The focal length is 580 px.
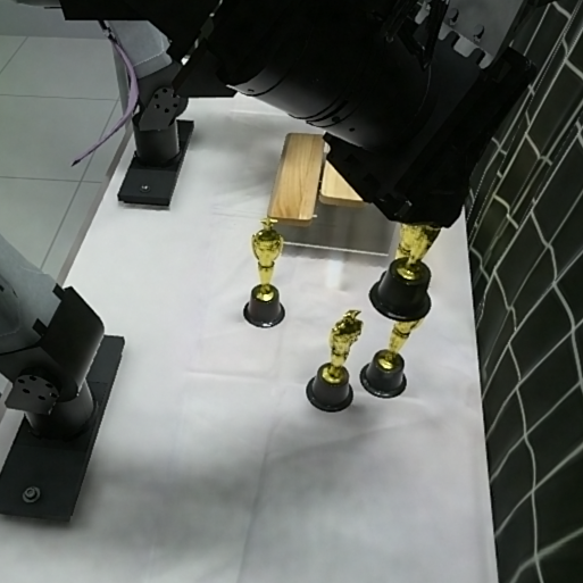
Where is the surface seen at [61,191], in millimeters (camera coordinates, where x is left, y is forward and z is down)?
(828, 2052, -358)

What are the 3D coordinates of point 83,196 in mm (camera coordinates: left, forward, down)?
(744, 2040, -338)

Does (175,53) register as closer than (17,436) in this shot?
Yes

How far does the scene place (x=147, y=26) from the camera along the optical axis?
0.723m

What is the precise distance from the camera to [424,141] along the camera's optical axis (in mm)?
316

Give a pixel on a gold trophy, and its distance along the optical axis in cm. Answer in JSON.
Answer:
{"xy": [388, 296], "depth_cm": 46.6}

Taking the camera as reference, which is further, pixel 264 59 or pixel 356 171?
pixel 356 171

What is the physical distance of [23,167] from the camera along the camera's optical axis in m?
2.142

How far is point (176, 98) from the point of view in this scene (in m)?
0.773

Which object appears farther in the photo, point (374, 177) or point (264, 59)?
point (374, 177)

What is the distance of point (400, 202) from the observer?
32.7 centimetres

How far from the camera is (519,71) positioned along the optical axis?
310 mm

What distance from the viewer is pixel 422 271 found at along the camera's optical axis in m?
0.460

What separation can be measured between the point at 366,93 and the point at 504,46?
0.070 m

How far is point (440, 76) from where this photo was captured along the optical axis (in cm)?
31.4

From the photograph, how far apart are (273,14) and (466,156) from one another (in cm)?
16.4

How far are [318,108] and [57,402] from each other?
0.347 m

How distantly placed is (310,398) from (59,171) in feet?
6.118
